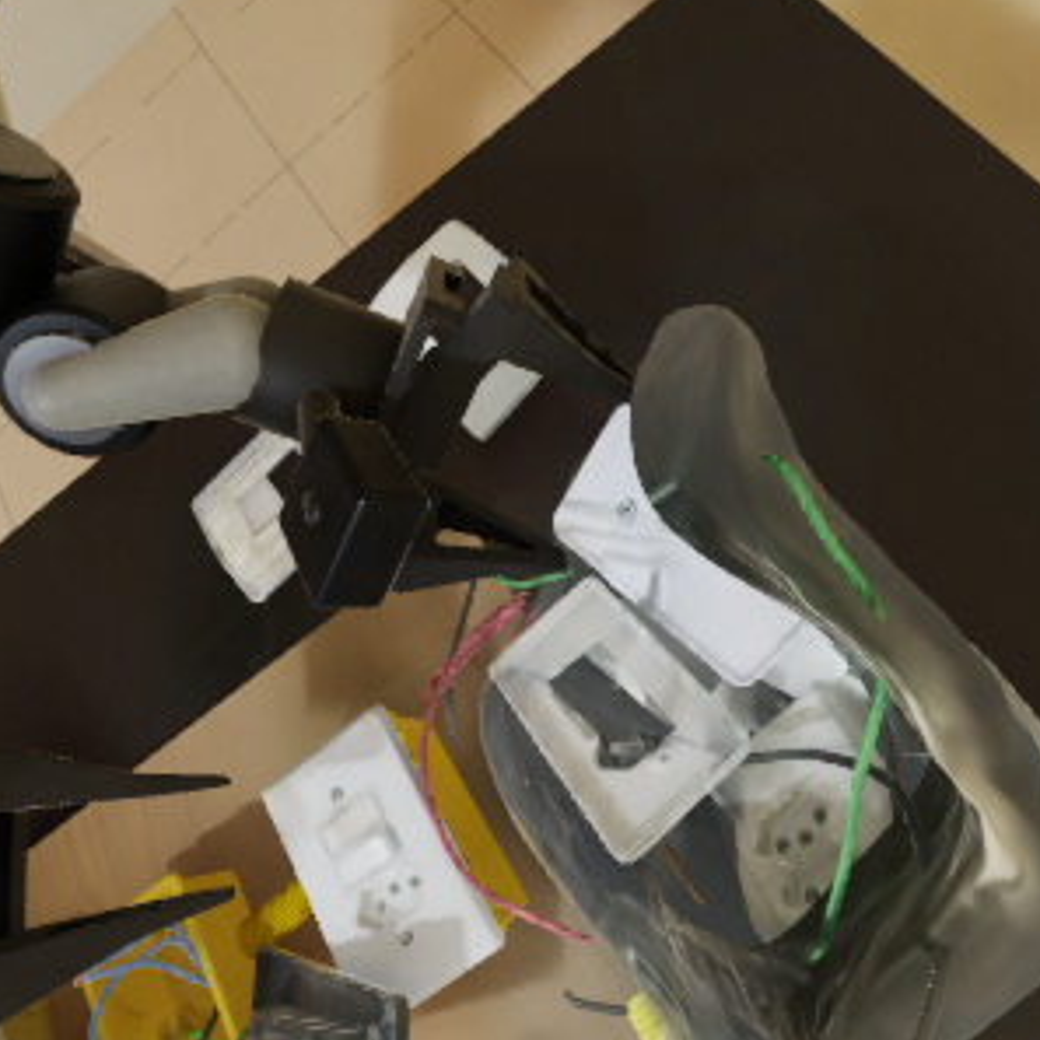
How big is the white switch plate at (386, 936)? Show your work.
True size ≈ 11.0 cm
Opposite edges: (315, 749), (441, 988)
Size in pixels = sqrt((441 - 315)^2 + (988 - 749)^2) = 270 px
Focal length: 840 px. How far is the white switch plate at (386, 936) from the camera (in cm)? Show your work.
Distance = focal length * true size / size in pixels = 840 * 11.0 / 270 = 34.2 cm
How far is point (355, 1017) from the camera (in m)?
0.33
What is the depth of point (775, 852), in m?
0.32
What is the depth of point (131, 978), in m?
0.41
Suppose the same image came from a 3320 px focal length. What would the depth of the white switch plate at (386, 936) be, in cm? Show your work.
Distance = focal length * true size / size in pixels = 3320 * 11.0 / 270 = 135.3 cm
